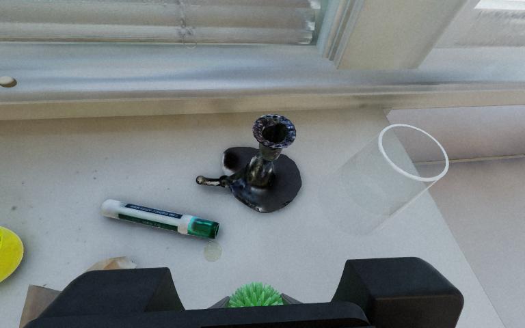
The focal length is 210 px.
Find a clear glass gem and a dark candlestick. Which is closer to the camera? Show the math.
Clear glass gem: at (215, 251), depth ≈ 21.0 cm
Dark candlestick: at (275, 172), depth ≈ 25.8 cm
Compare the depths: 21.0 < 25.8
Closer: clear glass gem
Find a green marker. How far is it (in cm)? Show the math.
Position in the image: (176, 225)
Edges: (101, 207), (188, 225)
Apparent size = √((188 − 101)² + (225 − 207)²) = 89 px
Actual size ≈ 9.1 cm
Distance from the camera = focal length × actual size ÷ apparent size = 210 × 9.1 ÷ 89 = 21.5 cm
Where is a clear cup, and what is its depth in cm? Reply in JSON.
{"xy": [392, 189], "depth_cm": 17.1}
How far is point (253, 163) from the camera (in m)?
0.233
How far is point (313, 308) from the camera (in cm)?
3.7
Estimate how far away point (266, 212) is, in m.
0.241
